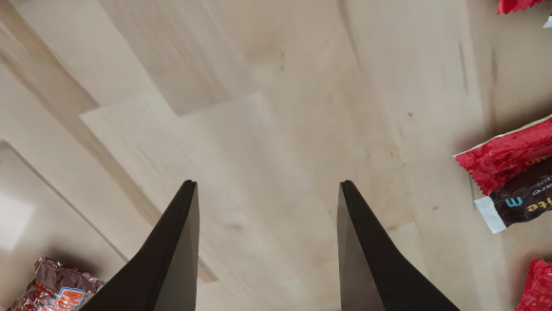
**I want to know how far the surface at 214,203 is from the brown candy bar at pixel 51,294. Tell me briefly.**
13.0 cm

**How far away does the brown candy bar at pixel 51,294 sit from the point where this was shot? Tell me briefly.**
About 31.9 cm from the camera.

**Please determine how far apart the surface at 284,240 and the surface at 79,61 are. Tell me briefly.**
Just about 15.9 cm.

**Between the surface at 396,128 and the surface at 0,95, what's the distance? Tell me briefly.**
Best guess: 19.1 cm.

